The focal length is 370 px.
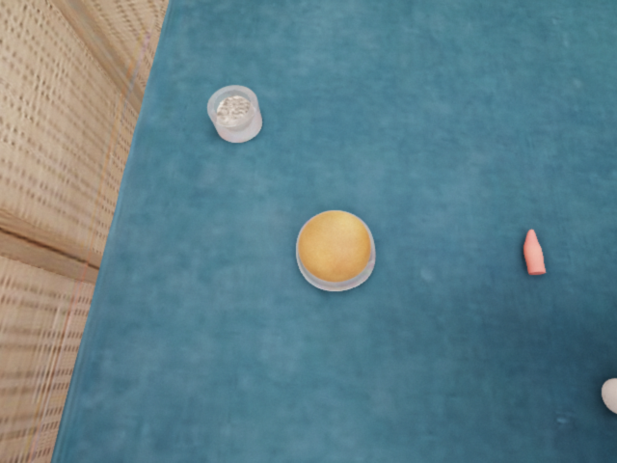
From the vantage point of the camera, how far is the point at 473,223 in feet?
1.365

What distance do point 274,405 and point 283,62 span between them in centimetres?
42.3

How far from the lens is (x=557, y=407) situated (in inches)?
13.80

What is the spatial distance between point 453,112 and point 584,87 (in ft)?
0.560

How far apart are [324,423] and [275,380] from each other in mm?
62

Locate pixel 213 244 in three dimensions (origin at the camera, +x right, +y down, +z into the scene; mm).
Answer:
(-107, 15, 423)

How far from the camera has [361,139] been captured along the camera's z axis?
460 mm

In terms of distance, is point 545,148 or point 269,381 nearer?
point 269,381

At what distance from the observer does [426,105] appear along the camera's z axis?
47.2 cm

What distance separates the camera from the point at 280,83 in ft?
1.624

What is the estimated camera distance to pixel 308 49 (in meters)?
0.512

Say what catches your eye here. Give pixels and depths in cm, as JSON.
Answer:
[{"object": "brown bread bun", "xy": [342, 246], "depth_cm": 36.3}]

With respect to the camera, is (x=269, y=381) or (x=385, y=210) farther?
(x=385, y=210)

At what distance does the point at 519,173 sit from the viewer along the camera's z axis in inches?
17.09

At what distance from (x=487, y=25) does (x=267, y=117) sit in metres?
0.329

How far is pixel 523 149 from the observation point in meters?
0.445

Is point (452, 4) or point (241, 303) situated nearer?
point (241, 303)

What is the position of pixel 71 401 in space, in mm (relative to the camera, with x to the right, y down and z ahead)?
(-235, 169, 374)
